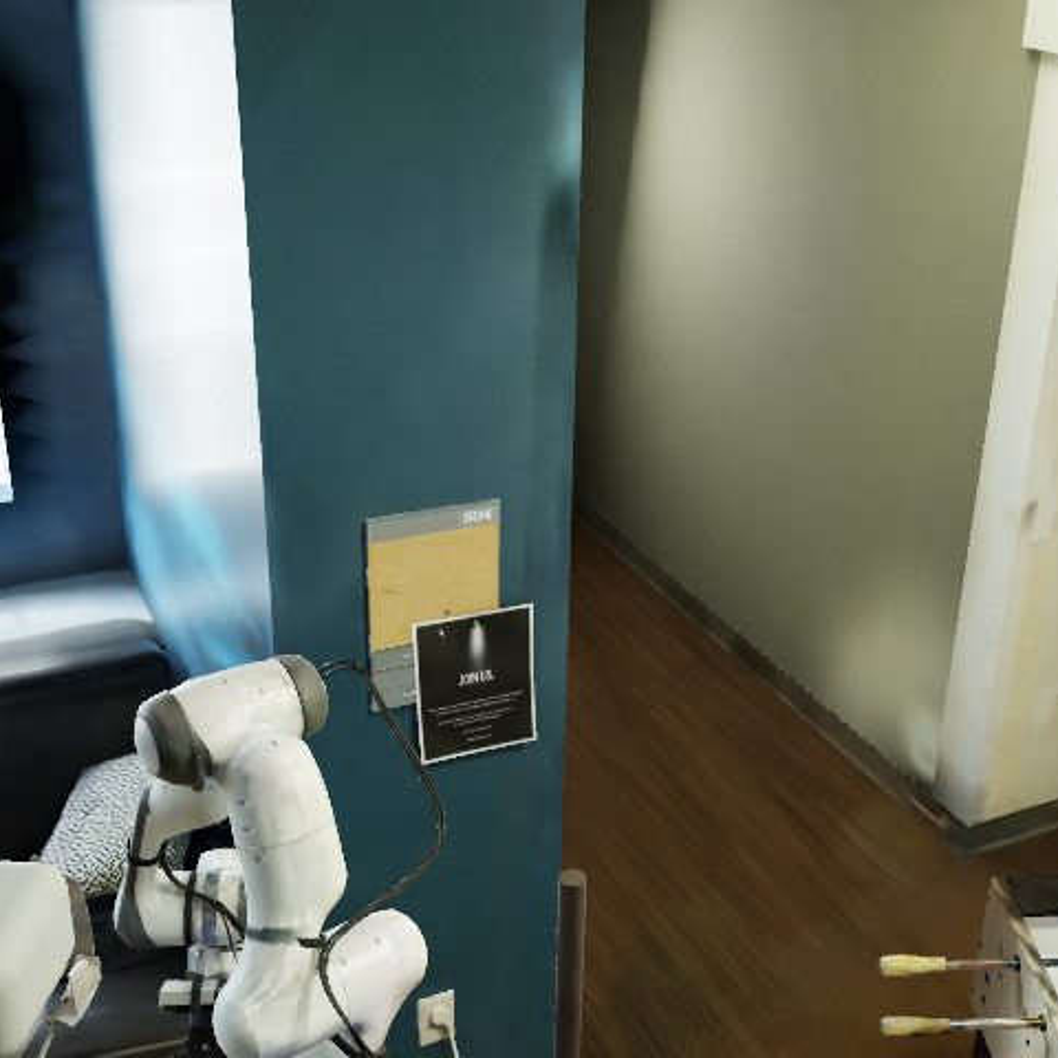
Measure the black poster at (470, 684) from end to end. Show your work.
Physical span ≈ 21.3 cm
Opposite edges: (417, 688), (533, 680)
Span in pixels = √((533 − 417)² + (688 − 680)²) = 116 px
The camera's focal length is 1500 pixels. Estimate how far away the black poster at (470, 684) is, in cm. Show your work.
Depth = focal length × physical span / span in pixels = 1500 × 21.3 / 116 = 275.4 cm
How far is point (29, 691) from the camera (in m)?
3.131
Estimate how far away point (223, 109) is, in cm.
217.1
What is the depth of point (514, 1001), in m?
3.032
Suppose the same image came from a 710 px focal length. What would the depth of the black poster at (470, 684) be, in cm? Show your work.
Depth = focal length × physical span / span in pixels = 710 × 21.3 / 116 = 130.4 cm
